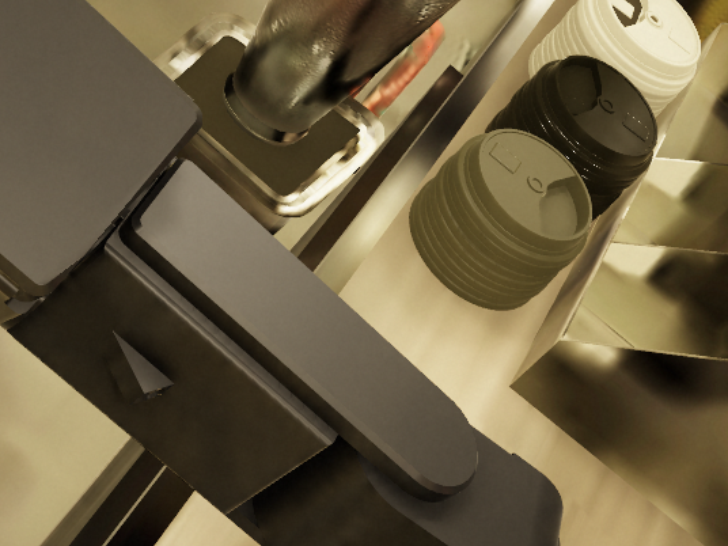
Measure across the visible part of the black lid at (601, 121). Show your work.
Actual size ≈ 9.2 cm
Opposite edges: (544, 64), (647, 167)
Apparent size = √((647 - 544)² + (167 - 64)²) = 146 px
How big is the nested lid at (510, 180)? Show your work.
Actual size ≈ 9.3 cm
Opposite edges: (468, 139), (581, 251)
Apparent size = √((581 - 468)² + (251 - 139)²) = 159 px
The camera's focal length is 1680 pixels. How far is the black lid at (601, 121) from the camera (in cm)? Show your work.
Depth = focal length · actual size / apparent size = 1680 · 9.2 / 146 = 105.9 cm
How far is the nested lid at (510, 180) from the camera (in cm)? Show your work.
Depth = focal length · actual size / apparent size = 1680 · 9.3 / 159 = 98.3 cm
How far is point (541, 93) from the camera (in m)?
1.043
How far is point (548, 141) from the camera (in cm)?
103.4
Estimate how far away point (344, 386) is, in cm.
56.6
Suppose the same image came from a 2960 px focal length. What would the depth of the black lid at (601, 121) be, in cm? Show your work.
Depth = focal length · actual size / apparent size = 2960 · 9.2 / 146 = 186.5 cm
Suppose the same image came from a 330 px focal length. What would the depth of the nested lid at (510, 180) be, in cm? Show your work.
Depth = focal length · actual size / apparent size = 330 · 9.3 / 159 = 19.3 cm
